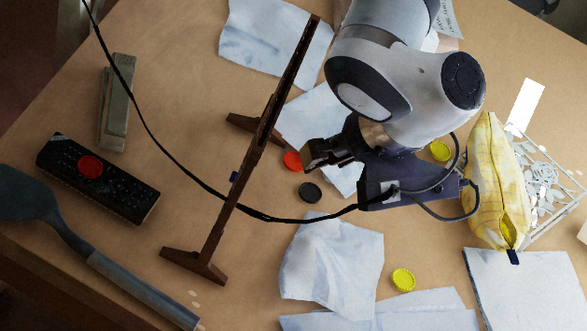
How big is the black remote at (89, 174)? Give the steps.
Actual size: about 16.1 cm
Edge pixels: (43, 146), (151, 211)
Apparent size = sqrt((151 - 43)^2 + (211 - 146)^2) = 126 px
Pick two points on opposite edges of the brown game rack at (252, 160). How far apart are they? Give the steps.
Actual size: about 35.9 cm
Edge pixels: (191, 271), (314, 15)
Apparent size = sqrt((314 - 191)^2 + (271 - 15)^2) = 284 px
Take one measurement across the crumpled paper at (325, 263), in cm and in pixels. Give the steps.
Actual size: about 13.2 cm
Edge pixels: (286, 250), (377, 280)
Apparent size = sqrt((377 - 286)^2 + (280 - 250)^2) = 96 px
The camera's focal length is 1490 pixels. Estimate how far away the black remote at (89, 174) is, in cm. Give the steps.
Depth = focal length * actual size / apparent size = 1490 * 16.1 / 126 = 190.4 cm
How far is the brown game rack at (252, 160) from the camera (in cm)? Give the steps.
Depth = focal length * actual size / apparent size = 1490 * 35.9 / 284 = 188.3 cm
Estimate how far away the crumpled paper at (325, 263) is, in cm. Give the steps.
Depth = focal length * actual size / apparent size = 1490 * 13.2 / 96 = 204.9 cm
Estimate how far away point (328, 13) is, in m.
2.280
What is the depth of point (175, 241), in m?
1.902
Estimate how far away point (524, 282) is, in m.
2.032
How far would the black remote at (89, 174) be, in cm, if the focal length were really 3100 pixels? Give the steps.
Depth = focal length * actual size / apparent size = 3100 * 16.1 / 126 = 396.1 cm
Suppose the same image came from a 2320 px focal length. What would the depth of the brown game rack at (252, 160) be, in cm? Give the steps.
Depth = focal length * actual size / apparent size = 2320 * 35.9 / 284 = 293.3 cm
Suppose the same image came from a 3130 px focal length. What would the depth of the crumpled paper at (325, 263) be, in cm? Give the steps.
Depth = focal length * actual size / apparent size = 3130 * 13.2 / 96 = 430.4 cm
